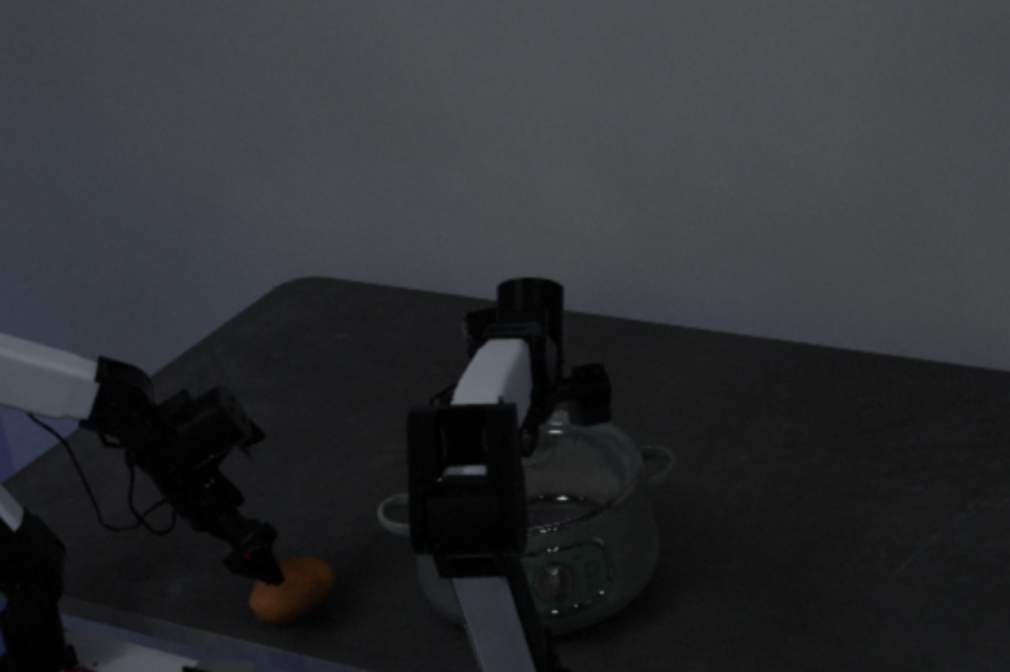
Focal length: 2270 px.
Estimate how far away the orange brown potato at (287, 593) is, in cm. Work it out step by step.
Real size ≈ 8.9 cm
Edges: (257, 618), (324, 563)
Apparent size = √((324 − 257)² + (618 − 563)²) = 87 px
Distance = focal length × real size ÷ apparent size = 2270 × 8.9 ÷ 87 = 232.2 cm
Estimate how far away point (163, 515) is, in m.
2.62
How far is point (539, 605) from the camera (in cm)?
222.3
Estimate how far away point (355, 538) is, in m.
2.51
